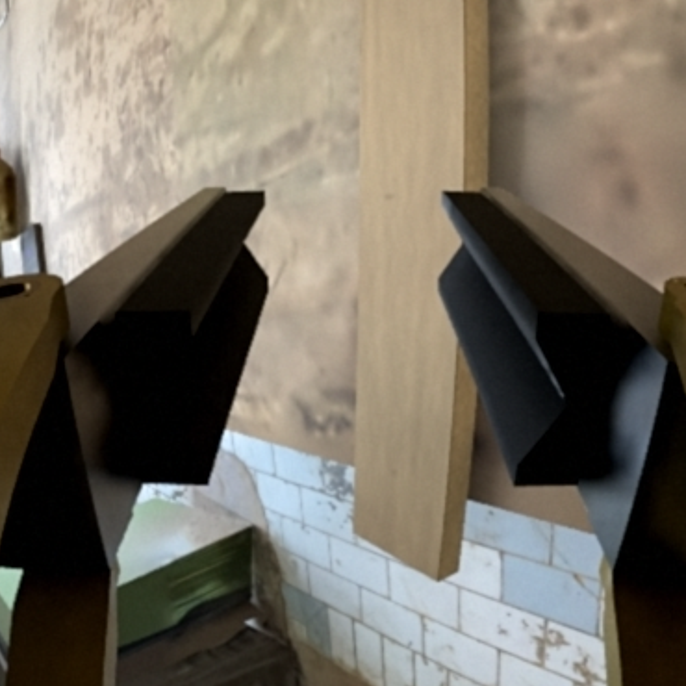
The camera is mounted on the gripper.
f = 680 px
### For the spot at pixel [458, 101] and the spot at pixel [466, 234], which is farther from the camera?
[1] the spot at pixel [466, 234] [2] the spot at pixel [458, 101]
2

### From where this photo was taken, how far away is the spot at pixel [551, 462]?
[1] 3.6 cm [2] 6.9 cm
2

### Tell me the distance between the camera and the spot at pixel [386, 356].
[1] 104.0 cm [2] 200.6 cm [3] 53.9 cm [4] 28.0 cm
4

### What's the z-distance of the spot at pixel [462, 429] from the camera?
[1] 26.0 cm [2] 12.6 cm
1

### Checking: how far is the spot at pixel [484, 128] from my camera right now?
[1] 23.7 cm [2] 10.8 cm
1

